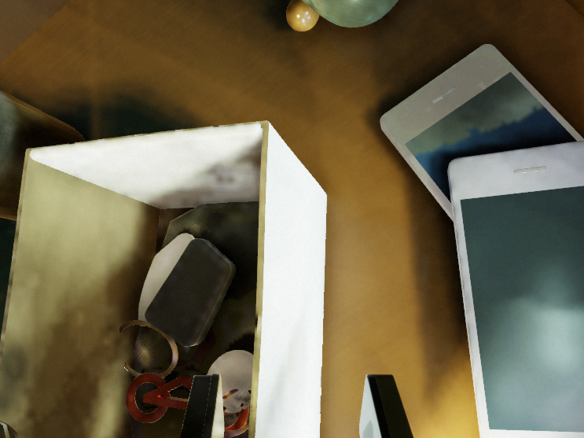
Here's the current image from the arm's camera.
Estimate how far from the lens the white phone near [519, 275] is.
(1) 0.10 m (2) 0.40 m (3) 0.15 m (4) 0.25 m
3
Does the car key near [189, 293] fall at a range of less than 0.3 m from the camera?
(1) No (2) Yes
2
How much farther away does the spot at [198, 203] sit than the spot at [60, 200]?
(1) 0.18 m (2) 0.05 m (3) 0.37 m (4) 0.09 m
2
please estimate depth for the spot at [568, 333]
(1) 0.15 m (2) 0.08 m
1
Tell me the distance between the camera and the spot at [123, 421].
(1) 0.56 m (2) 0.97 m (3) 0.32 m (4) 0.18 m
4
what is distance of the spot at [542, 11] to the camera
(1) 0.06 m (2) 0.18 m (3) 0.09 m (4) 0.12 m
2
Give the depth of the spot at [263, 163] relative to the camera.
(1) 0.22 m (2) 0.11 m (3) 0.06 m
2
